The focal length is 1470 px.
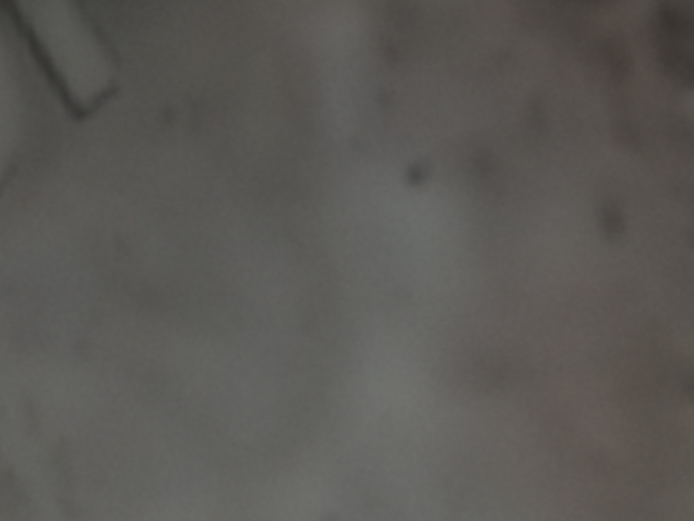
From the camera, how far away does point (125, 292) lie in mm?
154

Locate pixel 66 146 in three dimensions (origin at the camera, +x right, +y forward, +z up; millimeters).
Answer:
(-29, 155, 12)

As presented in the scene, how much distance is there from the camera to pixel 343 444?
14.2cm

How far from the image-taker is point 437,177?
0.425ft

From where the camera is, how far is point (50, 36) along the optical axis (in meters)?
0.153

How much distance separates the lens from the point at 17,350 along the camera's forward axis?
164 millimetres

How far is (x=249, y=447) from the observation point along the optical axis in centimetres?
14.9

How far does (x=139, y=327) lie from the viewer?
0.505ft

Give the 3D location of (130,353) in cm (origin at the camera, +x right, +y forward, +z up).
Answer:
(-2.3, 15.5, -1.0)

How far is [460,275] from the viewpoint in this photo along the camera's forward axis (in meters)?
0.130

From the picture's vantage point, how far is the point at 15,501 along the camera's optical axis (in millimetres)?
169

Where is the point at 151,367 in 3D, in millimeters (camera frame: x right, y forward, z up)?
(-20, 154, -11)
